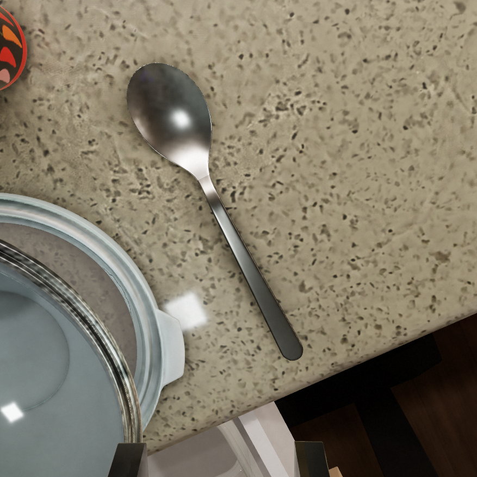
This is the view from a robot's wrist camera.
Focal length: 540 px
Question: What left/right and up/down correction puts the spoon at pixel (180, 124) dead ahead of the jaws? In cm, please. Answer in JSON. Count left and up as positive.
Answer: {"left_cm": 2.8, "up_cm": 7.7}

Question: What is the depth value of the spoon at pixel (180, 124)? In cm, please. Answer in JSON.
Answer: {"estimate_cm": 29.2}

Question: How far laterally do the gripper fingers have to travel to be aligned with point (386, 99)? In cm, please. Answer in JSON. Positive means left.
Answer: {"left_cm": -8.3}

